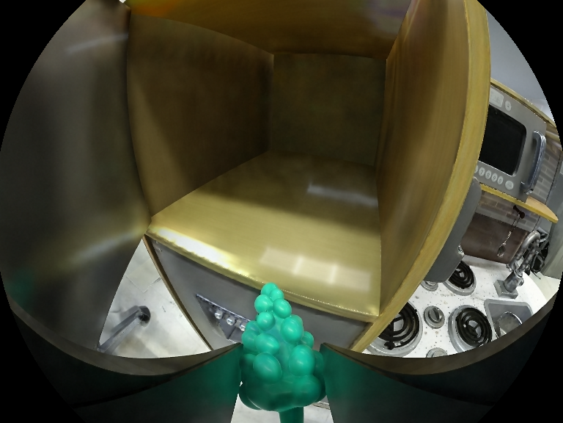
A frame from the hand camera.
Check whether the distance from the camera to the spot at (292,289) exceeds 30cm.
nope
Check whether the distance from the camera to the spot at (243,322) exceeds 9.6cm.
yep
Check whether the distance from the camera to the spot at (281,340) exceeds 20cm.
nope
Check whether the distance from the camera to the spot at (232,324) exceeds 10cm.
yep
